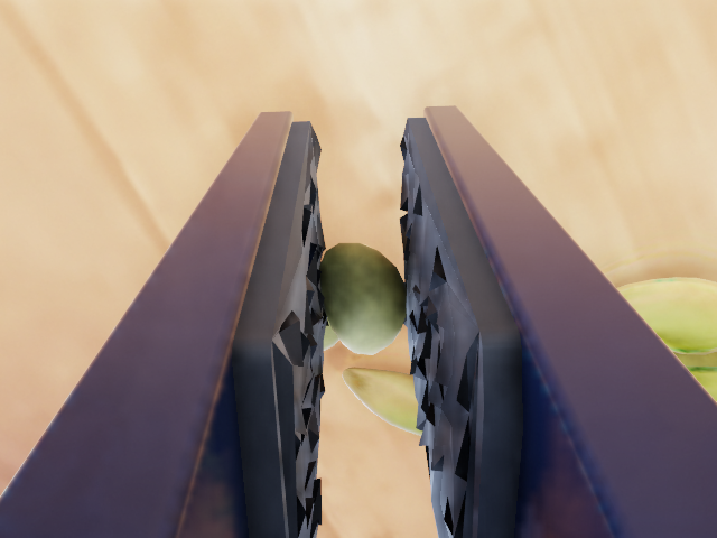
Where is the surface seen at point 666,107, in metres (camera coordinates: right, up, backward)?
(0.045, 0.024, -0.113)

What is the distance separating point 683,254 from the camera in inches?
4.82

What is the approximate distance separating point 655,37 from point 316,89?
4.9 centimetres

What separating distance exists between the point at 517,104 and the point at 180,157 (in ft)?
0.165

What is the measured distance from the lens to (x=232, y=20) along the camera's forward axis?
4.25 inches

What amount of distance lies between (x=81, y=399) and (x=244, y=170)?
0.034 metres

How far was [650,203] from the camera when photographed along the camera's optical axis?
0.391 ft

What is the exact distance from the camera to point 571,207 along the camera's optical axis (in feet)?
0.391

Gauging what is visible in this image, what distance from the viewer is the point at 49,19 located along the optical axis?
4.24 inches

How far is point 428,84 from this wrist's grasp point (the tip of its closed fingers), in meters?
0.033

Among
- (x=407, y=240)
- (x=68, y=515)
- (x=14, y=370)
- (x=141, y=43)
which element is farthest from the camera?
(x=14, y=370)

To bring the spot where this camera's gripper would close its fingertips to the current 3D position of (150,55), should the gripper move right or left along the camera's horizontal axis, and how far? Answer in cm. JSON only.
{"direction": "left", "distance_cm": 3.0}

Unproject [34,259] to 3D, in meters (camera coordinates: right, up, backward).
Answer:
(-0.051, 0.002, -0.122)

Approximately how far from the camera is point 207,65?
0.362ft

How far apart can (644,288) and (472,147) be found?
2.45 inches

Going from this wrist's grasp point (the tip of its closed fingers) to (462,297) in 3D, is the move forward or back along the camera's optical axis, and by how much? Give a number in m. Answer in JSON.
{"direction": "back", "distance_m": 0.045}

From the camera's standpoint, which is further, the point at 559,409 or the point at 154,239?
the point at 154,239

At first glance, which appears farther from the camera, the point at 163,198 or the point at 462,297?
the point at 163,198

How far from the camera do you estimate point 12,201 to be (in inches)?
4.65

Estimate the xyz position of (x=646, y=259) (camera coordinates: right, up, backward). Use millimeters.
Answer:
(46, 2, -123)

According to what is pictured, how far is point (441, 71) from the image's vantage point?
0.364 ft

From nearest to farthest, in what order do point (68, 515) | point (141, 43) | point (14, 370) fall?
point (68, 515) → point (141, 43) → point (14, 370)

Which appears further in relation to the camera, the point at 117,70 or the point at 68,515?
the point at 117,70

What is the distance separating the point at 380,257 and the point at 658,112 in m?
0.055

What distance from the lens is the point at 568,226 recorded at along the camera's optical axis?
120 mm

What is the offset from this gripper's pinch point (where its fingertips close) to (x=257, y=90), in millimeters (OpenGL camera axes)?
(-15, 21, -23)

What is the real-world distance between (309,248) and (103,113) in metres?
0.058
